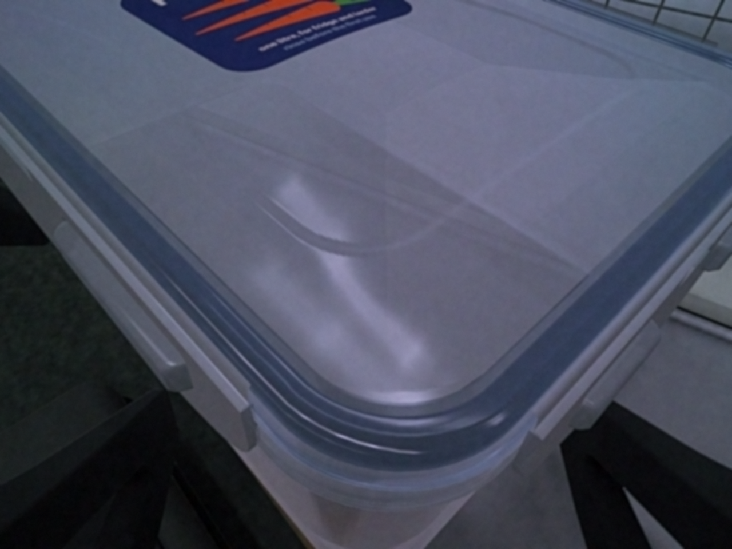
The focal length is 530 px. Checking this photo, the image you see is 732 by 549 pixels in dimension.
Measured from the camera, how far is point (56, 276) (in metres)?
1.01

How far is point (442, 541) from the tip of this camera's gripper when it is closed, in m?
0.07

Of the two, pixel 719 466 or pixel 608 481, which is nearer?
pixel 719 466

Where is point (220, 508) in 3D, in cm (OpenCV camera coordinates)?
(-20.4, 32.7, 74.8)

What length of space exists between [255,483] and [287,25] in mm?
760

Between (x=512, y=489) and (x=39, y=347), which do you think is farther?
(x=39, y=347)

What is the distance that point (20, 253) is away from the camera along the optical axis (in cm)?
105.3

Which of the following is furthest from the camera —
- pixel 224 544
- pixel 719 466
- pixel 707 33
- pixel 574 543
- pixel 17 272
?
pixel 17 272

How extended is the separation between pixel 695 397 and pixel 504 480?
0.241 ft

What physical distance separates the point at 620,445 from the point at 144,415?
0.08 meters

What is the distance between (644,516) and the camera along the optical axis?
15.6 centimetres

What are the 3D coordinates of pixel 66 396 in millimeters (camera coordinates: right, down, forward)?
(-367, 150, 655)

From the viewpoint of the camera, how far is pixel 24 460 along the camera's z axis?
602 millimetres

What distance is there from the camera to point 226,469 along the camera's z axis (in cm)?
78.2

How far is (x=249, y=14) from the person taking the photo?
4.51 inches

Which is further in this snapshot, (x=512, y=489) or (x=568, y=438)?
(x=512, y=489)

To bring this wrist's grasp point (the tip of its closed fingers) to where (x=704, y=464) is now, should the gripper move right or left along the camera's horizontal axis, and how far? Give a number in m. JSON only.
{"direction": "right", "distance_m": 0.046}

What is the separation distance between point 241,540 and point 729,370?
2.276 feet

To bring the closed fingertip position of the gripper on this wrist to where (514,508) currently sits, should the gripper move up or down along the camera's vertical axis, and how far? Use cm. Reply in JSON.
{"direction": "down", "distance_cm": 4.1}

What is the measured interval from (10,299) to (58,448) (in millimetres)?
503

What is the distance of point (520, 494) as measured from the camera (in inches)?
6.32

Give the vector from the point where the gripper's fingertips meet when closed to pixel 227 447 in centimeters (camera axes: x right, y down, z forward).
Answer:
(-20.9, 23.2, 69.0)

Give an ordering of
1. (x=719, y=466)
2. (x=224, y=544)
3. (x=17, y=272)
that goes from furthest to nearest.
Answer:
1. (x=17, y=272)
2. (x=224, y=544)
3. (x=719, y=466)

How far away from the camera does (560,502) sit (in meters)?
0.16

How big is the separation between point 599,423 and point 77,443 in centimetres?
8.7

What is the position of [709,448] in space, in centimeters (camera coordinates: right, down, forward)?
(10.8, 5.5, 16.8)

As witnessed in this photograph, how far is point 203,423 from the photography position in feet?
2.71
